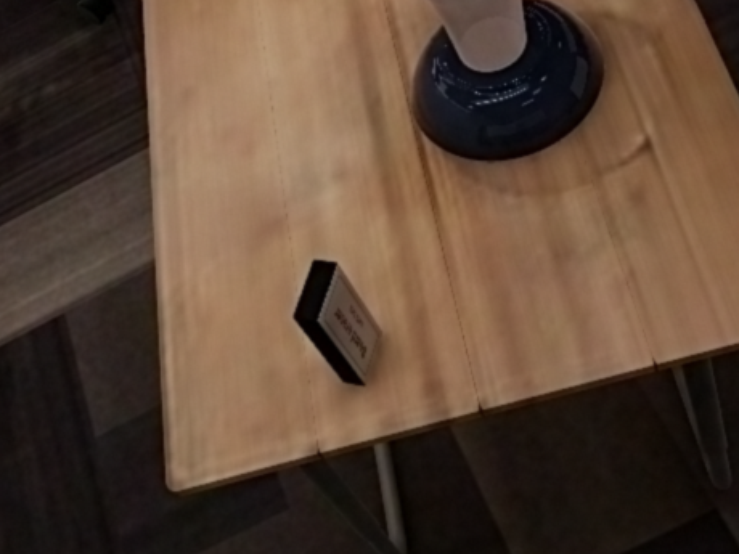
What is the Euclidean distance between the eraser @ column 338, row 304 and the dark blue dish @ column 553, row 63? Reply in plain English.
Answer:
Approximately 33.2 cm.
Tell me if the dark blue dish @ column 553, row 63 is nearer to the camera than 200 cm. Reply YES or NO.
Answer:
YES
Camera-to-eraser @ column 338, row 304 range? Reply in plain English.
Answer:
Its depth is about 94.2 cm.
